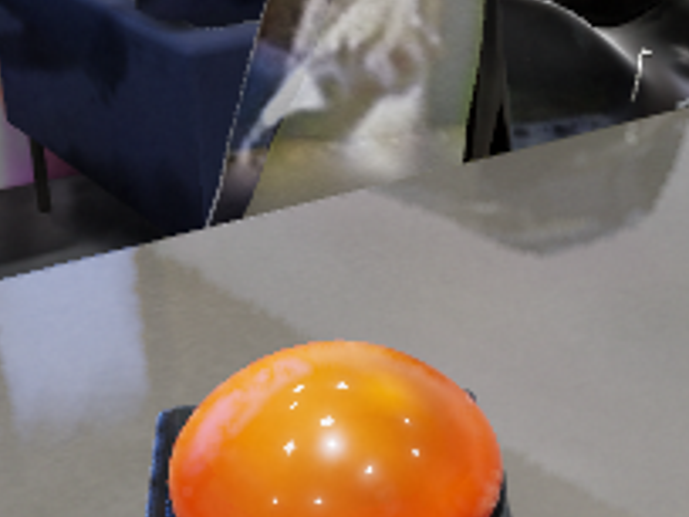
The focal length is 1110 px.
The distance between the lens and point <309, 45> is 88.9 cm.
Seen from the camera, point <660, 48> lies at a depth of 92.6 cm.
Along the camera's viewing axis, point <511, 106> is 83.7 cm out.
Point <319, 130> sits 91.0 cm from the camera.
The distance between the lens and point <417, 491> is 27.8 cm.
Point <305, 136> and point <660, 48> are 30.8 cm apart.
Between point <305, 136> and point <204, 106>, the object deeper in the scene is point <204, 106>.
